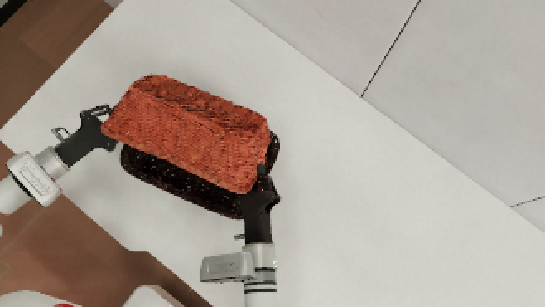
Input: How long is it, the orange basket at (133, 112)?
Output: 29.2 cm
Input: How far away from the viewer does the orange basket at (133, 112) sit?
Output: 87.5 cm
